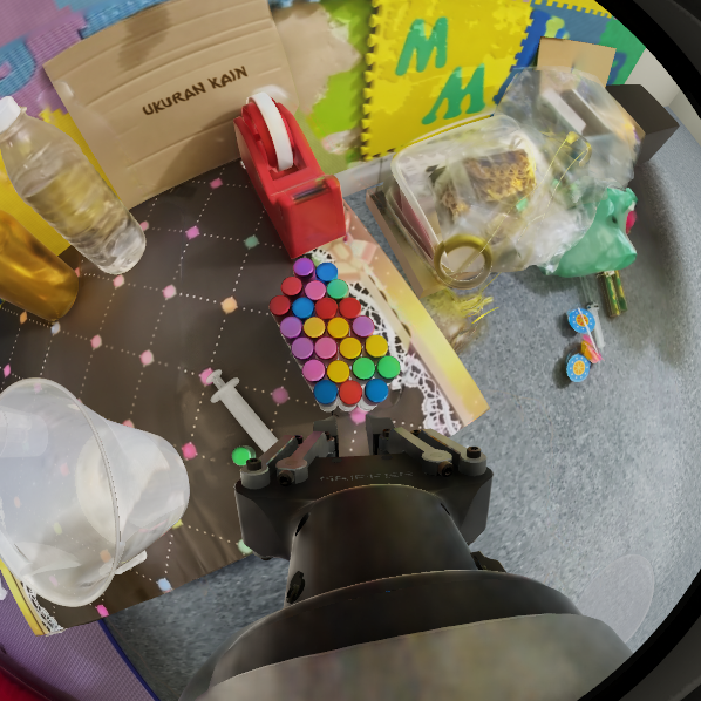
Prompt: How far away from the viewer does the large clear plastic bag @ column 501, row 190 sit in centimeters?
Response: 37

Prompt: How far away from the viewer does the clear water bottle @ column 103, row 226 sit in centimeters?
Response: 26

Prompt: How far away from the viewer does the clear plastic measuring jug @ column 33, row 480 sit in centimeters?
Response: 19

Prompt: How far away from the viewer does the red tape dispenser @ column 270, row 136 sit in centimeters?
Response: 28

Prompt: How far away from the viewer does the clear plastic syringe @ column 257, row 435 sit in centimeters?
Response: 29

